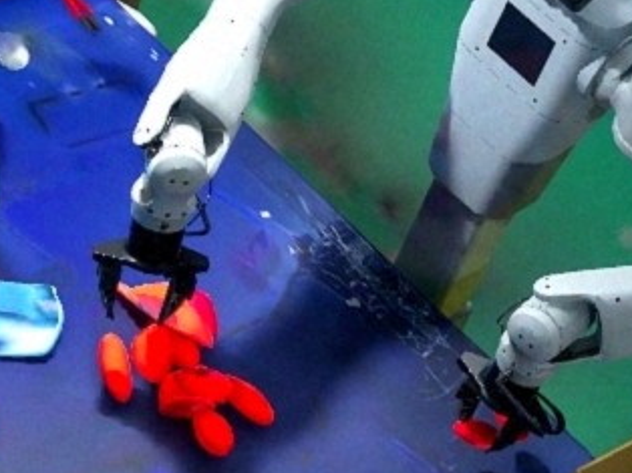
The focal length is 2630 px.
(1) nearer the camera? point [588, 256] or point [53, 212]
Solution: Between point [588, 256] and point [53, 212], the one that comes first in depth is point [53, 212].
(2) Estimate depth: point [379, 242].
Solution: Point [379, 242] is at a depth of 485 cm.
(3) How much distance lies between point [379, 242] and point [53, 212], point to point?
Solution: As the crow flies, point [379, 242] to point [53, 212] is 132 cm.
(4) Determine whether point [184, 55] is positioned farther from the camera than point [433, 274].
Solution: No.
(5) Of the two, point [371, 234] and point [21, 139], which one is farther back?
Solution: Between point [371, 234] and point [21, 139], the one lying at greater depth is point [371, 234].
